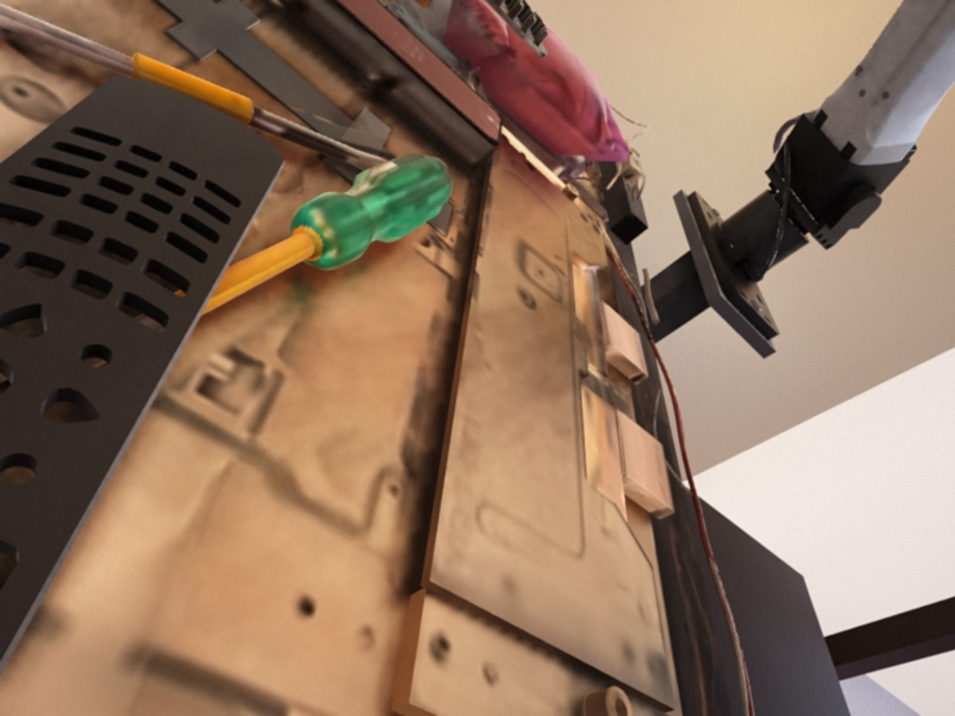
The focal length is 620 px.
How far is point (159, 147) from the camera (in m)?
0.162
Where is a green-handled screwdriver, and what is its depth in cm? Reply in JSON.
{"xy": [422, 181], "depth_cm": 22.6}
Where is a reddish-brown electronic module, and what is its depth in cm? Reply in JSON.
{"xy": [389, 31], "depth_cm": 31.1}
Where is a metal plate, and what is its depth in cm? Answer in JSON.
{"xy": [497, 474], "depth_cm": 18.9}
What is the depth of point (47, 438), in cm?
10.2
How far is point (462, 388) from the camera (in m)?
0.201
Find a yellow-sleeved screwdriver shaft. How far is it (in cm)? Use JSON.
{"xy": [227, 100], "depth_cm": 20.0}
